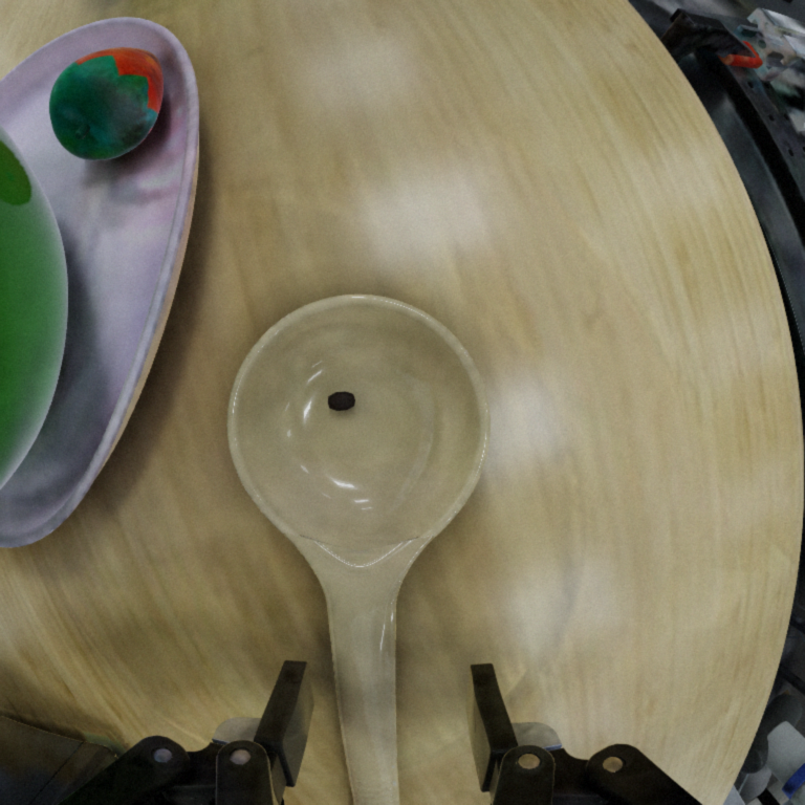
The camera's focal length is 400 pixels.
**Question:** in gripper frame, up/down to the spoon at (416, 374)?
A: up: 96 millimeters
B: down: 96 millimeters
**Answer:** A

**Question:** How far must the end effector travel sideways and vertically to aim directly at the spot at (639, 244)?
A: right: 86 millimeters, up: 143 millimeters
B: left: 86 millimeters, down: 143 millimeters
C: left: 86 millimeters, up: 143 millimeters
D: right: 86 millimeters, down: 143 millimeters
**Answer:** A

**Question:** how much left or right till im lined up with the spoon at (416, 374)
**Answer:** right: 8 millimeters

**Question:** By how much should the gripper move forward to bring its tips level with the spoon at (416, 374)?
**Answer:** 8 millimeters

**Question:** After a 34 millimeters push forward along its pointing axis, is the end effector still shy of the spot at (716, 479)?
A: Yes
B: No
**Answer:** B

